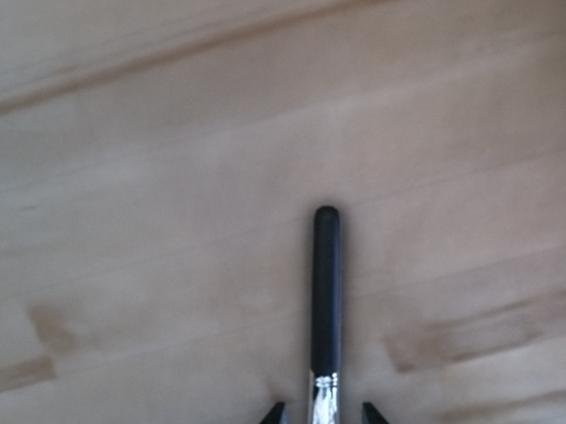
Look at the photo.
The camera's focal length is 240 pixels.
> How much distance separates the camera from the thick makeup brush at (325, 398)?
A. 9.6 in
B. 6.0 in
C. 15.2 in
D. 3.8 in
D
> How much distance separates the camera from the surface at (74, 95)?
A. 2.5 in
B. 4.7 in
B
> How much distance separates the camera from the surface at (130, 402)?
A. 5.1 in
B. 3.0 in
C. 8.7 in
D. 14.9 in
A
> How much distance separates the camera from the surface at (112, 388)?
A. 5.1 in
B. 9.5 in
A
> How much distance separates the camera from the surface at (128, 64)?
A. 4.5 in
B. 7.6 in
A
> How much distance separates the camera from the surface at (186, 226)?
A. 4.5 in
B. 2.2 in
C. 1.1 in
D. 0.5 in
A
